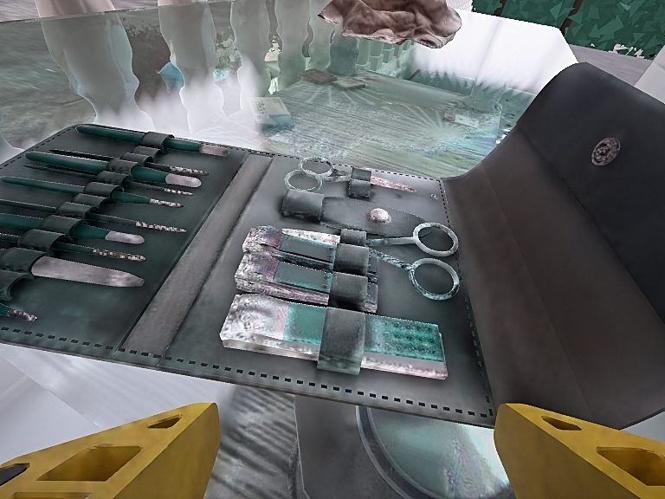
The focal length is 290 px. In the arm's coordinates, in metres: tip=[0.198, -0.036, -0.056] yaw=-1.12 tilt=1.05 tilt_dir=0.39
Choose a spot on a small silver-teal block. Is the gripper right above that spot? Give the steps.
Small silver-teal block: pixel (273, 274)
Where the gripper would land: (350, 428)
Offset right in the image ≈ -0.028 m
Offset up in the image ≈ 0.043 m
Image right, in the arm's axes = (cos(yaw), sin(yaw)) = (cos(-1.12), sin(-1.12)) = (0.436, -0.900)
Image up, in the arm's axes = (-sin(yaw), cos(yaw)) = (0.900, 0.436)
Move = offset right · image right + offset up · image up = -0.028 · (0.436, -0.900) + 0.043 · (0.900, 0.436) = (0.026, 0.044) m
Goal = tip + move = (0.198, -0.036) + (0.026, 0.044) = (0.224, 0.008) m
Length of the move = √(0.026² + 0.044²) = 0.051 m
Lined up (within 0.02 m)? 0.051 ≥ 0.02, so no
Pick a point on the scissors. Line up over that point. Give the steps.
Scissors: pixel (390, 242)
Where the gripper would land: (350, 428)
Offset right in the image ≈ 0.020 m
Offset up in the image ≈ 0.071 m
Image right, in the arm's axes = (cos(yaw), sin(yaw)) = (cos(-1.12), sin(-1.12)) = (0.436, -0.900)
Image up, in the arm's axes = (-sin(yaw), cos(yaw)) = (0.900, 0.436)
Move = offset right · image right + offset up · image up = 0.020 · (0.436, -0.900) + 0.071 · (0.900, 0.436) = (0.073, 0.013) m
Goal = tip + move = (0.198, -0.036) + (0.073, 0.013) = (0.271, -0.023) m
Length of the move = √(0.073² + 0.013²) = 0.074 m
Lined up before moving (within 0.02 m)? 0.074 ≥ 0.02, so no
